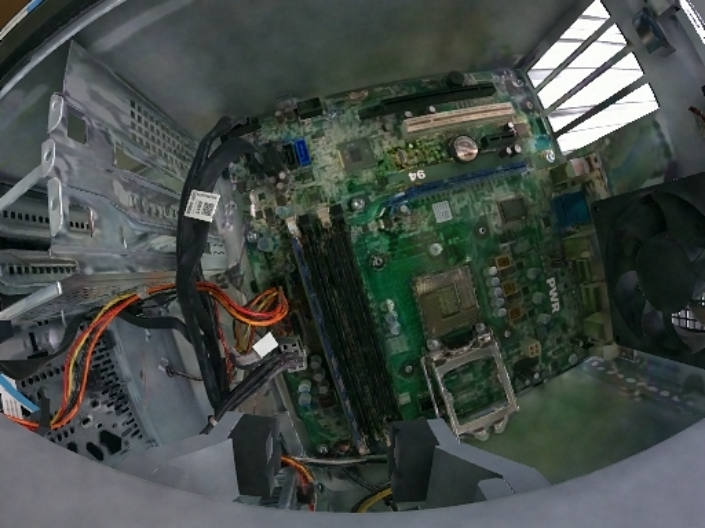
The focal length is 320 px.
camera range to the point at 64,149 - 7 cm
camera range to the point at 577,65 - 23 cm
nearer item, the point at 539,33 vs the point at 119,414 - the point at 539,33
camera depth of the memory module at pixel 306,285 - 18 cm
